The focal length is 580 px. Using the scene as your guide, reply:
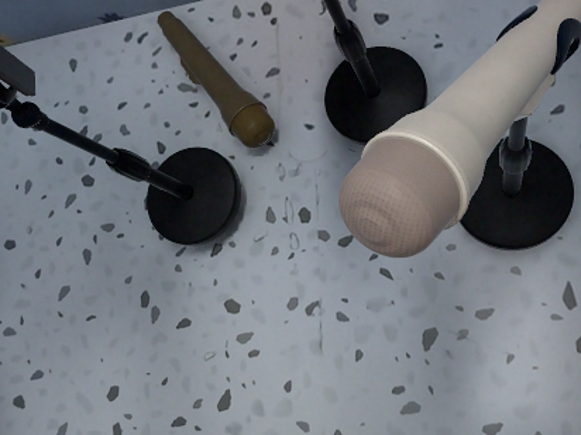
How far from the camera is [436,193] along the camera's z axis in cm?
22.3

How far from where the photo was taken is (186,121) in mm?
723

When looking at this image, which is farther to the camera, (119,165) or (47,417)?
(47,417)

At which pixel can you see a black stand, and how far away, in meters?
(199, 209), 0.644 meters

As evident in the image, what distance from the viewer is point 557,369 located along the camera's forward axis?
1.746ft

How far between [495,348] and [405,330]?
0.285ft

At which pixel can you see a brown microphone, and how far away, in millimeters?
[243,114], 642 millimeters

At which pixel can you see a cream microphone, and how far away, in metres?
(381,204), 0.221 metres

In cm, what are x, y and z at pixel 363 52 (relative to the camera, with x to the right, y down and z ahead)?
(6.7, -15.2, 53.8)

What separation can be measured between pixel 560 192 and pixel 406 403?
251 millimetres

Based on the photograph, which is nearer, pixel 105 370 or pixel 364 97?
pixel 364 97

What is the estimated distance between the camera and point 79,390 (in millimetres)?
687

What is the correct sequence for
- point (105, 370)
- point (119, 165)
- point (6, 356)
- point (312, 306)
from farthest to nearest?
point (6, 356), point (105, 370), point (312, 306), point (119, 165)

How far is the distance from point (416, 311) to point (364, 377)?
0.279ft

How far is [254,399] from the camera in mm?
618

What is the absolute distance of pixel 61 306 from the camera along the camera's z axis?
72.1 centimetres

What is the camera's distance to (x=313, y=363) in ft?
1.988

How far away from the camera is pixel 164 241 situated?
0.695m

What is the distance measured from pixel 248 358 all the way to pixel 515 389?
0.886ft

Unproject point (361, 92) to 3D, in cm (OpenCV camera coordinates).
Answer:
(7.7, -13.6, 63.3)
